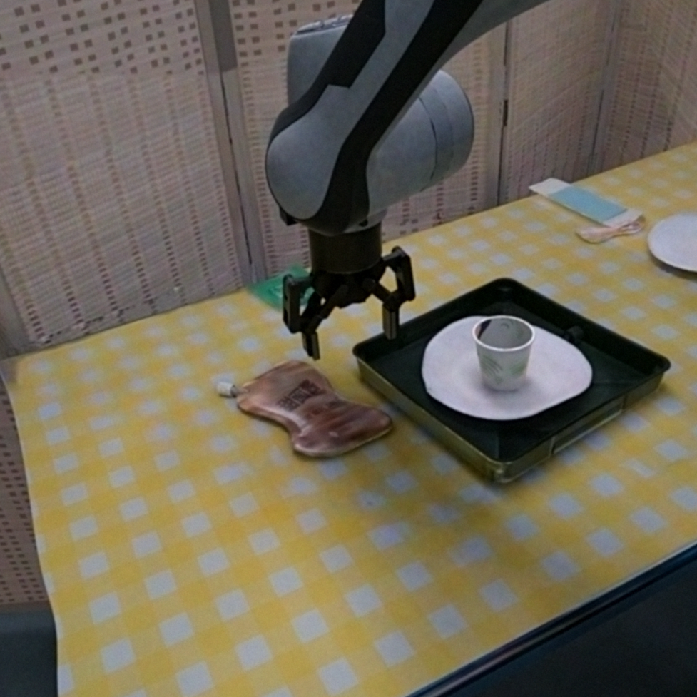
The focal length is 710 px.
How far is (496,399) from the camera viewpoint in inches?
33.65

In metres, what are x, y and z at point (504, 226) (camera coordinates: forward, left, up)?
(1.225, -0.264, 0.206)

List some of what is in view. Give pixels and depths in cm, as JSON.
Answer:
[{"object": "brown spouted pouch", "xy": [315, 424], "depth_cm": 82.5}, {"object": "paper cup", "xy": [501, 372], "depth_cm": 84.1}]

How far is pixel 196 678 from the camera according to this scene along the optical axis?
23.15 inches

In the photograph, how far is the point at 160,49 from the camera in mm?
1096

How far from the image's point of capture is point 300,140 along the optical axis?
0.509 m

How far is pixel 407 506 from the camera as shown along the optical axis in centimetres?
73.4

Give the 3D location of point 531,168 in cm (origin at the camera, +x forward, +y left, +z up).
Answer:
(152.5, -38.2, 37.8)

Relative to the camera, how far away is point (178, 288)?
4.198 feet

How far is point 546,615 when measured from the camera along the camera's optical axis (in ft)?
2.035

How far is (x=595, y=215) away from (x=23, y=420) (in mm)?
949

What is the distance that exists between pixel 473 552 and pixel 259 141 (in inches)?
34.18

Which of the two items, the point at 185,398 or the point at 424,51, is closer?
the point at 424,51

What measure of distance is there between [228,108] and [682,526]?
0.955m

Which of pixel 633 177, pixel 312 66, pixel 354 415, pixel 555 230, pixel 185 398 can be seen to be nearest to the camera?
pixel 312 66

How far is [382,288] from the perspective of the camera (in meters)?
0.759

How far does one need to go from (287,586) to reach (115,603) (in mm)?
164

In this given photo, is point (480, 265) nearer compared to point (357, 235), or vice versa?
point (357, 235)
